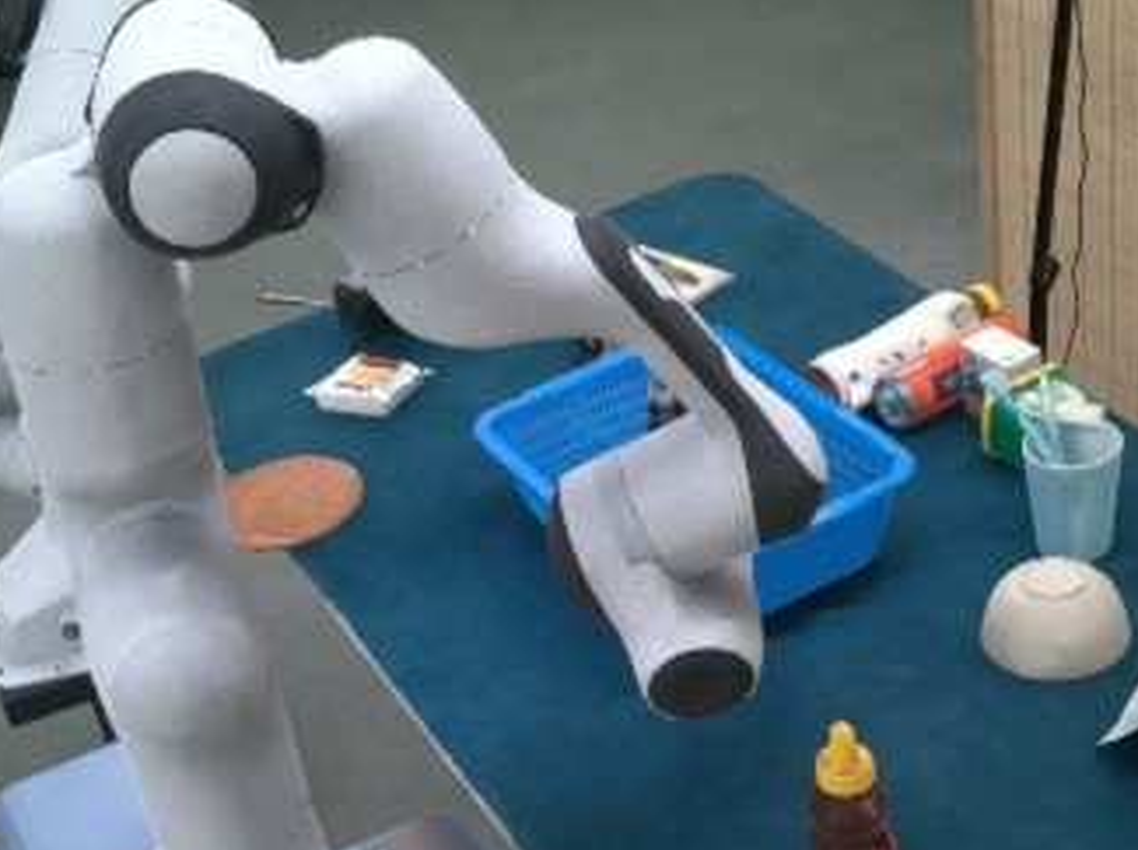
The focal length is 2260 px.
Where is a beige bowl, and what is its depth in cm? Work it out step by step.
Position in the image: (1066, 599)
Edges: (983, 619), (1127, 619)
Size in pixels = 1127 − 983 = 144 px
Physical size ≈ 11.0 cm
Depth = focal length × physical size ÷ size in pixels = 2260 × 11.0 ÷ 144 = 172.6 cm
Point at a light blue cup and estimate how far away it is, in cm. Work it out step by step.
Position in the image: (1080, 536)
Edges: (1030, 482), (1116, 482)
Size in pixels = 1116 − 1030 = 86 px
Physical size ≈ 6.8 cm
Depth = focal length × physical size ÷ size in pixels = 2260 × 6.8 ÷ 86 = 178.7 cm
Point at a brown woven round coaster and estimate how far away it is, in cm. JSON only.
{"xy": [292, 487], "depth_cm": 220.2}
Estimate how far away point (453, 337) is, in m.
1.327
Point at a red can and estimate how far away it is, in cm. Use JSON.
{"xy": [926, 390], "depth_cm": 208.2}
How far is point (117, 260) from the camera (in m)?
1.280
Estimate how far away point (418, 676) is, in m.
1.925
